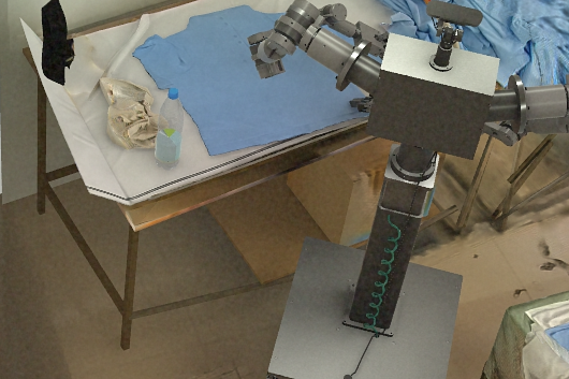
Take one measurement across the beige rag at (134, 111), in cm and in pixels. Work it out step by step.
Physical size: about 15.0 cm
Endpoints: (107, 116), (151, 109)
Size in the image = sqrt((151 - 107)^2 + (116 - 109)^2) = 45 px
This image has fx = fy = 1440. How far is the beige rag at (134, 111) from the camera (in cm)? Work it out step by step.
Distance from the camera = focal length * physical size / size in the image = 1440 * 15.0 / 45 = 480.0 cm
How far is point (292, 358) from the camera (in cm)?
470.4
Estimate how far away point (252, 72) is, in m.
4.95
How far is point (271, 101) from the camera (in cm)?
486.0
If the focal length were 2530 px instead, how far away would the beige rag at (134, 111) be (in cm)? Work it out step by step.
Distance from the camera = focal length * physical size / size in the image = 2530 * 15.0 / 45 = 843.3 cm
